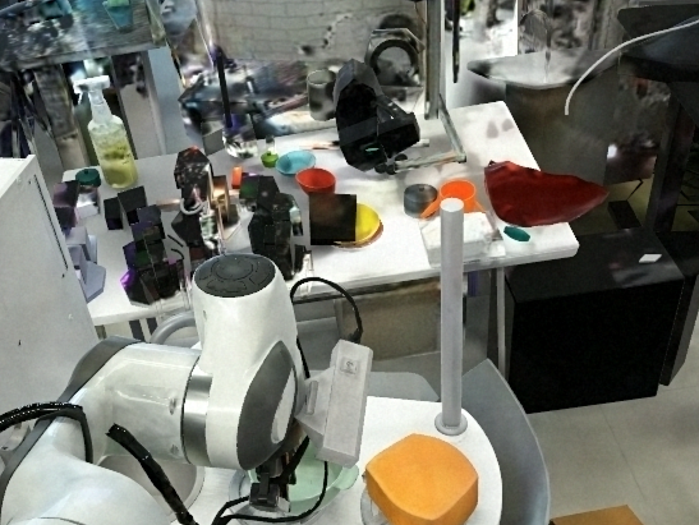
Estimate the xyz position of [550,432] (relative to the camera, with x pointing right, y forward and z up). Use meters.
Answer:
(0.510, 2.276, -0.433)

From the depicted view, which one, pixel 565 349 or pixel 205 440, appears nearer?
pixel 205 440

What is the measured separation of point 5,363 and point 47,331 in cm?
9.9

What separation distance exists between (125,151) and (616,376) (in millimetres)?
1346

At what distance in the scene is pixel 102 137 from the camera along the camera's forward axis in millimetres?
2076

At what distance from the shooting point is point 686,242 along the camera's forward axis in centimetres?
222.0

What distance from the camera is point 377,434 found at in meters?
1.181

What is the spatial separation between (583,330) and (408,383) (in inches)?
29.20

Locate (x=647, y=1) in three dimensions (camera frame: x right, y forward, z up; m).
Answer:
(0.728, 2.219, 0.638)

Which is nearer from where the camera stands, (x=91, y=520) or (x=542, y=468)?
(x=91, y=520)

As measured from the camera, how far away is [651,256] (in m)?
2.138

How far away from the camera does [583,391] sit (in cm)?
228.9

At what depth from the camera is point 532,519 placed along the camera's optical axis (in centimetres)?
122.0

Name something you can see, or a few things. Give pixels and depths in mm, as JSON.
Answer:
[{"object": "orange block", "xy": [435, 498], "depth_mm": 1000}, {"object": "spray bottle", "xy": [114, 138], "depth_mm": 2088}]

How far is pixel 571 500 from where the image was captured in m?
2.119

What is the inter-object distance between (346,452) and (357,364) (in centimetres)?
10.4

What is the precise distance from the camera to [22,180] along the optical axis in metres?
1.045

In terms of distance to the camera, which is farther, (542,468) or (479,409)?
(479,409)
